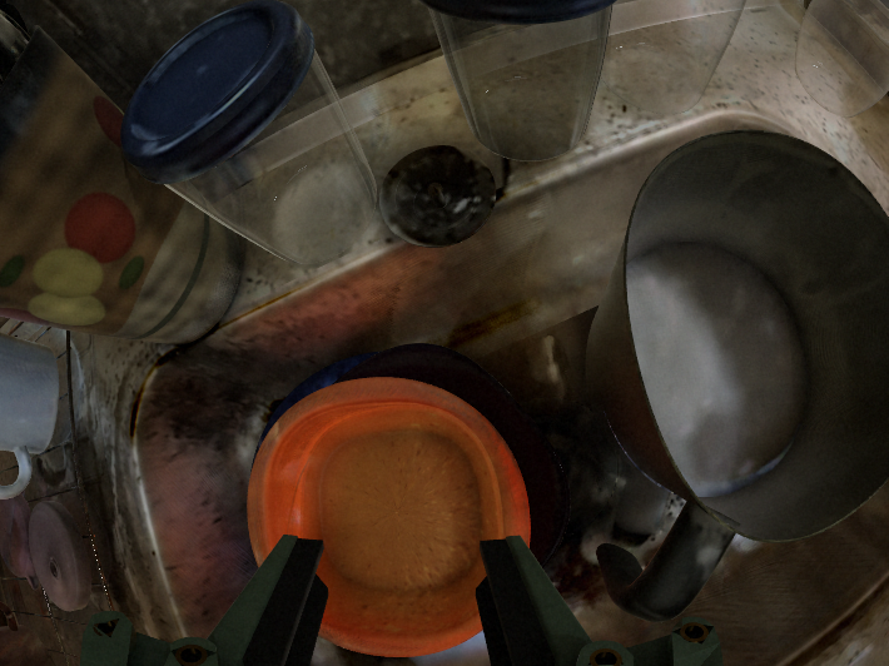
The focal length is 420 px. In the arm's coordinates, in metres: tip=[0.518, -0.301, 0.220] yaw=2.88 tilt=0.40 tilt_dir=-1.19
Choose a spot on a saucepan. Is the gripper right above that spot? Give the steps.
Saucepan: pixel (698, 358)
Spot straight below the gripper: (462, 498)
Error right in the picture ≈ 0.148 m
Error up in the picture ≈ 0.073 m
Picture right, in the arm's axes = (cos(yaw), sin(yaw)) = (cos(2.88), sin(2.88)) = (-0.966, 0.259)
Picture up, in the arm's axes = (-sin(yaw), cos(yaw)) = (-0.259, -0.966)
Move = error right * picture right + error up * picture up = 0.148 * (-0.966, 0.259) + 0.073 * (-0.259, -0.966) = (-0.162, -0.032) m
Target = tip + move = (0.518, -0.301) + (-0.162, -0.032) = (0.356, -0.333) m
Distance to move = sqrt((-0.162)^2 + (-0.032)^2) = 0.165 m
Lined up (within 0.02 m)? 0.165 >= 0.02, so no
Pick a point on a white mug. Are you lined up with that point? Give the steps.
White mug: pixel (21, 378)
Spot straight below the gripper: (462, 498)
Error right in the picture ≈ -0.246 m
Error up in the picture ≈ 0.053 m
Picture right, in the arm's axes = (cos(yaw), sin(yaw)) = (cos(2.88), sin(2.88)) = (-0.966, 0.259)
Picture up, in the arm's axes = (-sin(yaw), cos(yaw)) = (-0.259, -0.966)
Move = error right * picture right + error up * picture up = -0.246 * (-0.966, 0.259) + 0.053 * (-0.259, -0.966) = (0.224, -0.115) m
Target = tip + move = (0.518, -0.301) + (0.224, -0.115) = (0.742, -0.416) m
Distance to move = sqrt(0.224^2 + (-0.115)^2) = 0.252 m
Lined up (within 0.02 m)? 0.252 >= 0.02, so no
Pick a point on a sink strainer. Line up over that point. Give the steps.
Sink strainer: pixel (418, 187)
Spot straight below the gripper: (462, 498)
Error right in the picture ≈ -0.006 m
Error up in the picture ≈ 0.161 m
Picture right, in the arm's axes = (cos(yaw), sin(yaw)) = (cos(2.88), sin(2.88)) = (-0.966, 0.259)
Picture up, in the arm's axes = (-sin(yaw), cos(yaw)) = (-0.259, -0.966)
Move = error right * picture right + error up * picture up = -0.006 * (-0.966, 0.259) + 0.161 * (-0.259, -0.966) = (-0.036, -0.157) m
Target = tip + move = (0.518, -0.301) + (-0.036, -0.157) = (0.482, -0.458) m
Distance to move = sqrt((-0.036)^2 + (-0.157)^2) = 0.161 m
Already lined up (within 0.02 m)? 0.161 >= 0.02, so no
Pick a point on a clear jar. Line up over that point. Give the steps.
Clear jar: pixel (307, 198)
Spot straight below the gripper: (462, 498)
Error right in the picture ≈ -0.039 m
Error up in the picture ≈ 0.128 m
Picture right, in the arm's axes = (cos(yaw), sin(yaw)) = (cos(2.88), sin(2.88)) = (-0.966, 0.259)
Picture up, in the arm's axes = (-sin(yaw), cos(yaw)) = (-0.259, -0.966)
Move = error right * picture right + error up * picture up = -0.039 * (-0.966, 0.259) + 0.128 * (-0.259, -0.966) = (0.005, -0.134) m
Target = tip + move = (0.518, -0.301) + (0.005, -0.134) = (0.523, -0.435) m
Distance to move = sqrt(0.005^2 + (-0.134)^2) = 0.134 m
Already lined up (within 0.02 m)? 0.134 >= 0.02, so no
